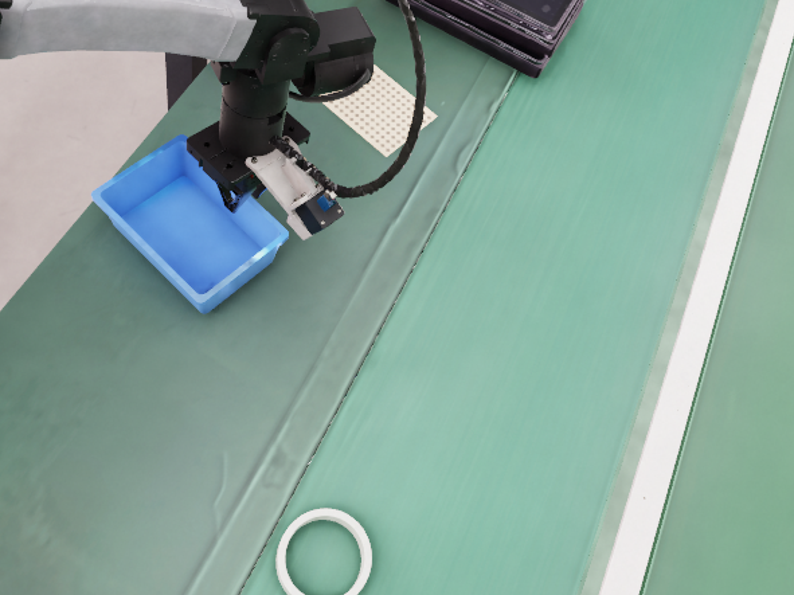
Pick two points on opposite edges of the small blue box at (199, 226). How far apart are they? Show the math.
Physical span ~ 17.2 cm
Edge pixels: (135, 163), (251, 278)
Apparent span = sqrt((251 - 135)**2 + (278 - 163)**2) = 163 px
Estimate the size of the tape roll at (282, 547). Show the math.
Physical span ~ 8.7 cm
Edge pixels: (288, 594), (359, 523)
Apparent span = sqrt((359 - 288)**2 + (594 - 523)**2) = 100 px
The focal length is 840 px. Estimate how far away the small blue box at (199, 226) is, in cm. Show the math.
Depth = focal length * physical span / apparent span = 840 * 17.2 / 163 = 88.6 cm
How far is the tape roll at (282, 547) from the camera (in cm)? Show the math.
Depth = focal length * physical span / apparent span = 840 * 8.7 / 100 = 73.1 cm
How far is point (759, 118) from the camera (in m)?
1.176
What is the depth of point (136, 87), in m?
1.866
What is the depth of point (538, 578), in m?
0.810
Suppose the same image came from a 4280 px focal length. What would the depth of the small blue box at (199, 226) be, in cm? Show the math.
Depth = focal length * physical span / apparent span = 4280 * 17.2 / 163 = 451.6 cm
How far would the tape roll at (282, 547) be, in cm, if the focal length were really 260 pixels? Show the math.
Depth = focal length * physical span / apparent span = 260 * 8.7 / 100 = 22.6 cm
